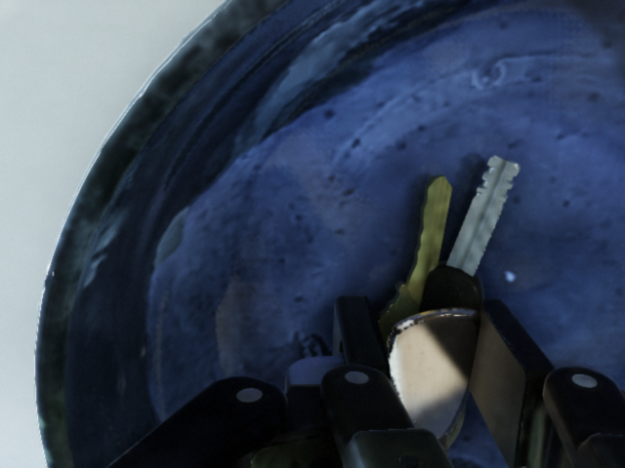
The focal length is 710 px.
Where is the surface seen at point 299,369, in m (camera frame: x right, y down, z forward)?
(-0.003, 0.026, 0.135)

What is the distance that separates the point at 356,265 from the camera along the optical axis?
0.17 m

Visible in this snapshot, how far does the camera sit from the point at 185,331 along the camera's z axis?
155mm

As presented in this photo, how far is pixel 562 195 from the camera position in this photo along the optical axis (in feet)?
0.53

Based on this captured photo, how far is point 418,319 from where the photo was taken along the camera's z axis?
0.511 ft

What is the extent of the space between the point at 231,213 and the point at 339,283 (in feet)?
0.11

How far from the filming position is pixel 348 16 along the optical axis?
12.4cm

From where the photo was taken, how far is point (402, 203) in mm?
161

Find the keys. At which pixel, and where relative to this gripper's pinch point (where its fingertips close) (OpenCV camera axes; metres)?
[427, 373], offset (0.002, 0.008, -0.006)

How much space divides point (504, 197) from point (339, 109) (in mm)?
40

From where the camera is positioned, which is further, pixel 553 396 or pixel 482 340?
pixel 482 340

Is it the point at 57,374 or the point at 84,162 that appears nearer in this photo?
the point at 57,374

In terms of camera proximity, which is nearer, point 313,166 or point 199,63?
point 199,63

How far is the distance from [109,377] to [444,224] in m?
0.08

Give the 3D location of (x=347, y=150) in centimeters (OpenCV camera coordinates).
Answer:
(0.7, -1.8, 15.1)

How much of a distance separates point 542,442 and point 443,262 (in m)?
0.05

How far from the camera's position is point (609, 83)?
14.8cm

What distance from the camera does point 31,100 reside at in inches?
6.62
